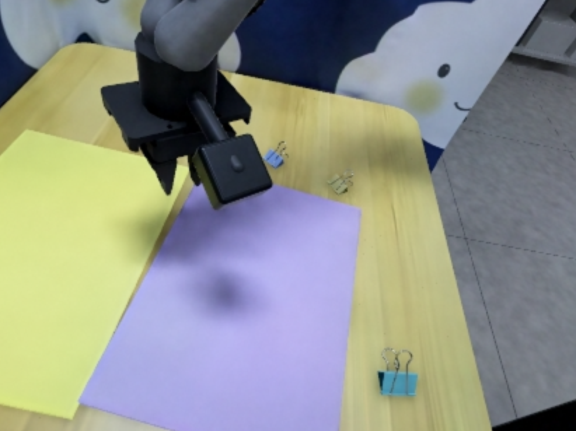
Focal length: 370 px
Give me the range from the camera to the purple paper sheet located at (208, 354). Answer in inches.
13.1
Looking at this photo, what's the depth of the spot at (482, 231)? Answer in inches.
62.5
So how much further back is the spot at (540, 314) than the teal binder clip located at (394, 388), then? Answer in inches.
40.4
Depth to the spot at (117, 351), please. Answer in inches.
12.6
